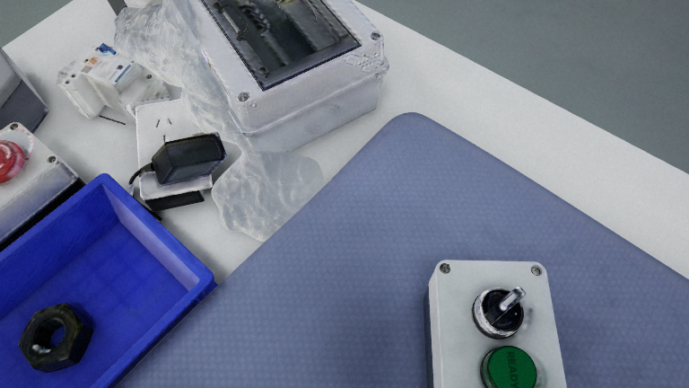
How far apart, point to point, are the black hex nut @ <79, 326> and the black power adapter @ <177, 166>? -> Around 149mm, point to point.
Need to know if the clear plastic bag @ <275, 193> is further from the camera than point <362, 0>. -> No
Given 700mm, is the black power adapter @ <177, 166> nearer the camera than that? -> Yes
